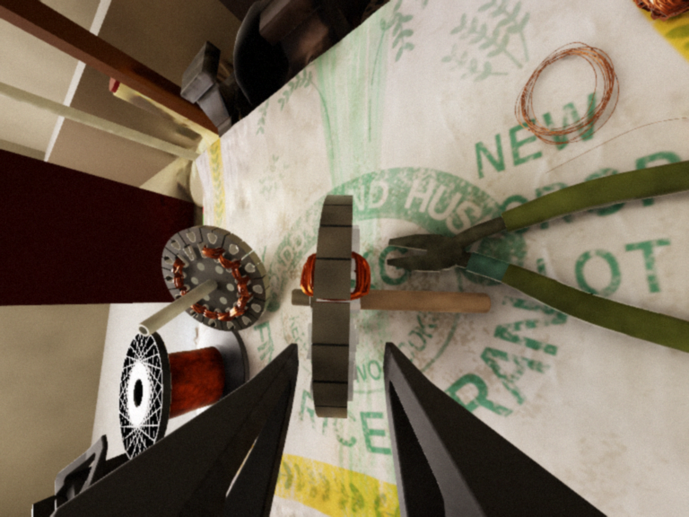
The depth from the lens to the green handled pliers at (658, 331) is 107 mm.
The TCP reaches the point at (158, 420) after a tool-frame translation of 161 mm to the left, 131 mm down and 57 mm forward.
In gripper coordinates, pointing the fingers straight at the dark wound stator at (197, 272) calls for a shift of 158 mm to the left and 34 mm down.
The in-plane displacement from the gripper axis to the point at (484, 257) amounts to 86 mm to the right and 24 mm up.
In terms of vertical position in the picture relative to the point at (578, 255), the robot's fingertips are further down.
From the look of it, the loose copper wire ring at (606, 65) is 134 mm from the camera.
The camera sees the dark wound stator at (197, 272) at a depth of 265 mm.
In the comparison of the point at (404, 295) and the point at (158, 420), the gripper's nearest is the point at (404, 295).
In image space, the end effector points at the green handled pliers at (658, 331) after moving up.
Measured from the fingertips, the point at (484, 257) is 106 mm away.
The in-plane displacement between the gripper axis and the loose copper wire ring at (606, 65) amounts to 142 mm to the right and 126 mm up.
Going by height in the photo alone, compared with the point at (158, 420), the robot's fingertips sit higher.
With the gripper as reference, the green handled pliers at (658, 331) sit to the right.
